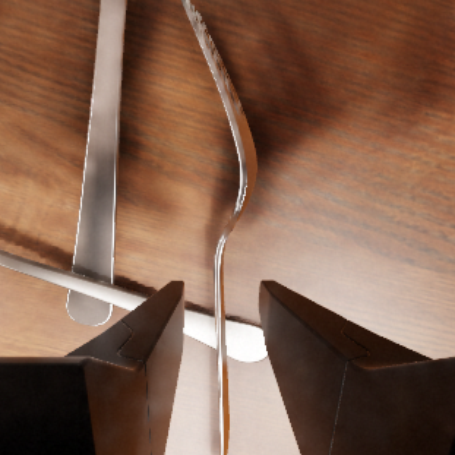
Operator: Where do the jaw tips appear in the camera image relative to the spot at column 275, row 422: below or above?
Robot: above
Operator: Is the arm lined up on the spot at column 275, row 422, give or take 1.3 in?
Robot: no
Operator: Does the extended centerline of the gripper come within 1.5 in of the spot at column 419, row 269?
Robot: no
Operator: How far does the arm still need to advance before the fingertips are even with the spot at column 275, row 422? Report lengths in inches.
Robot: 0.9 in
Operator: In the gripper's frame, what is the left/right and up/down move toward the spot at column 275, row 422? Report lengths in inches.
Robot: right: 1.2 in, down: 3.1 in
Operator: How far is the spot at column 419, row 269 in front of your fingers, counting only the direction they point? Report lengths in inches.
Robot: 1.0 in
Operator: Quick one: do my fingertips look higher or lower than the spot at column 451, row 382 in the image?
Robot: higher
